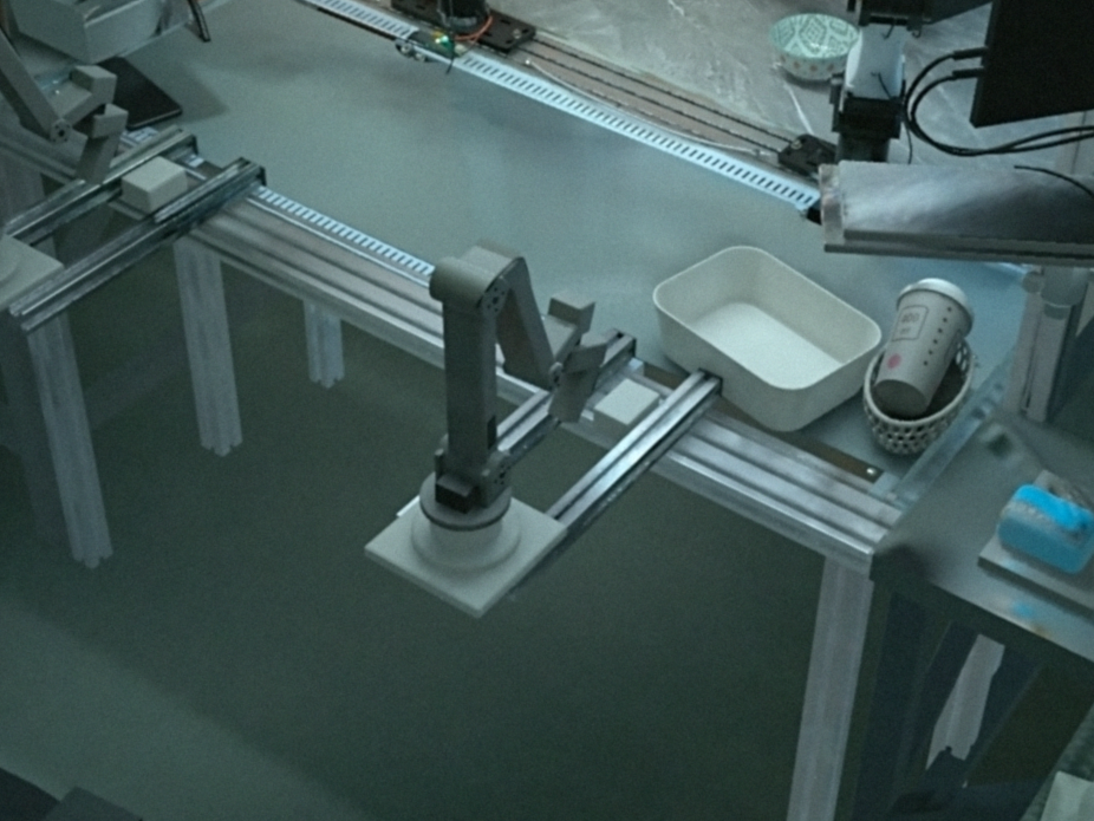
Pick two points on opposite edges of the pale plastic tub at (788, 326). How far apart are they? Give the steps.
True size ≈ 23.1 cm
Opposite edges: (673, 276), (852, 395)
Apparent size = √((852 − 673)² + (395 − 276)²) = 215 px
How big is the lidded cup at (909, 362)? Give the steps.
True size ≈ 14.4 cm
Opposite edges: (887, 408), (950, 283)
Apparent size = √((950 − 887)² + (408 − 283)²) = 140 px
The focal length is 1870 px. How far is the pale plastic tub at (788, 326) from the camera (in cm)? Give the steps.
Depth = focal length × true size ÷ apparent size = 1870 × 23.1 ÷ 215 = 200.9 cm
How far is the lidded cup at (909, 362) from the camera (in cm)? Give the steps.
Depth = focal length × true size ÷ apparent size = 1870 × 14.4 ÷ 140 = 192.3 cm
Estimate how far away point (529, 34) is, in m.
2.475
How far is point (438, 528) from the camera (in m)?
1.664
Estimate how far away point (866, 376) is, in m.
1.896
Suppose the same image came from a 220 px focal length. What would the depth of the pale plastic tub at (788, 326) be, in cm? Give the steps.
Depth = focal length × true size ÷ apparent size = 220 × 23.1 ÷ 215 = 23.6 cm
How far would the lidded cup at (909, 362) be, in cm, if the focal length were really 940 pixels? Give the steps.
Depth = focal length × true size ÷ apparent size = 940 × 14.4 ÷ 140 = 96.7 cm
